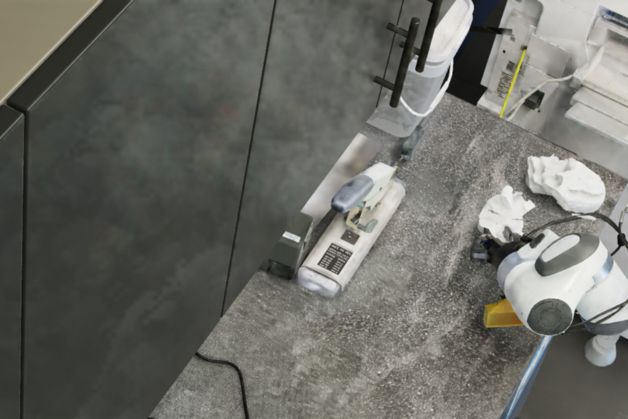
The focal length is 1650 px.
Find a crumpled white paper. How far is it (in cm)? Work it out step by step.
Pixel: (499, 214)
Edge pixels: (485, 204), (523, 223)
Size in the image = sqrt((523 - 485)**2 + (223 - 204)**2) = 42 px
True size ~ 7.7 cm
Distance from the camera = focal length * true size / size in the image = 1650 * 7.7 / 42 = 302.5 cm
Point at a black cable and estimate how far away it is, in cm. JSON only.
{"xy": [245, 406], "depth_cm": 271.0}
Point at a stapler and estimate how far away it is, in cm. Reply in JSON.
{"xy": [319, 275], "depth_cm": 288.4}
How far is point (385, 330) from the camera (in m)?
2.860
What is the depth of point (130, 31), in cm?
129.4
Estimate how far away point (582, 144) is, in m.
3.631
